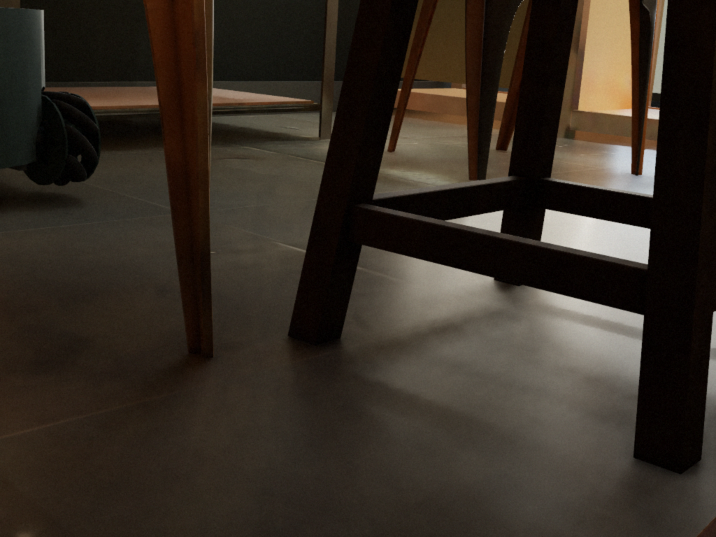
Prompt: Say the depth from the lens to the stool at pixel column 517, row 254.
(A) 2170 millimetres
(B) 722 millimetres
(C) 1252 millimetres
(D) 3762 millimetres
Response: B

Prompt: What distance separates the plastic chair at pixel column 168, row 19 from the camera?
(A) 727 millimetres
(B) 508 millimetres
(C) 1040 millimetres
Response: A

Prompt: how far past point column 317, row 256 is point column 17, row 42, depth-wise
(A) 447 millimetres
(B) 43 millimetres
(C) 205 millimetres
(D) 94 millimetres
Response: A

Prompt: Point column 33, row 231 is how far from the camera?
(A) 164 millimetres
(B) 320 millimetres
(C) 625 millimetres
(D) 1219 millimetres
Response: D

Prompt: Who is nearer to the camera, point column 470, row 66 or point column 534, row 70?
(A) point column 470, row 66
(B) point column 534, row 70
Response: B

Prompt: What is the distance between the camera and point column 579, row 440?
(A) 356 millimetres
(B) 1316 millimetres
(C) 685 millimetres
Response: C

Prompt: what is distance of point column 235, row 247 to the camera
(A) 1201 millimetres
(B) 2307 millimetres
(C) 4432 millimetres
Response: A

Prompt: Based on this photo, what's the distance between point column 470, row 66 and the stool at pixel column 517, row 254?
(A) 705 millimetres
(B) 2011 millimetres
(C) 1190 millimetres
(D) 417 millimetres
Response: C

